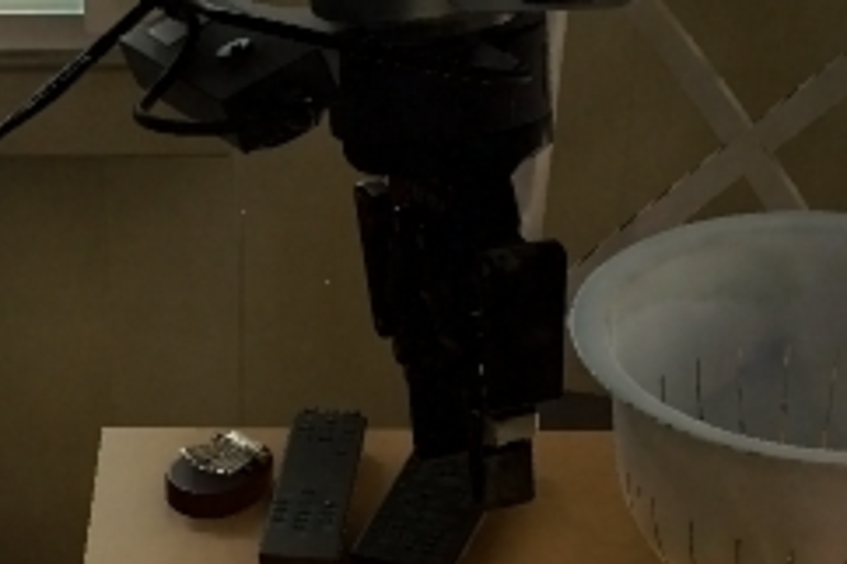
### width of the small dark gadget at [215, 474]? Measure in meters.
~0.06 metres

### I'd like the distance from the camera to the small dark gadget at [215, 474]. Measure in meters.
~1.68 metres

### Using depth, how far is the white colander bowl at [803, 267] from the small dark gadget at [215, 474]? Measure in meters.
~0.35 metres

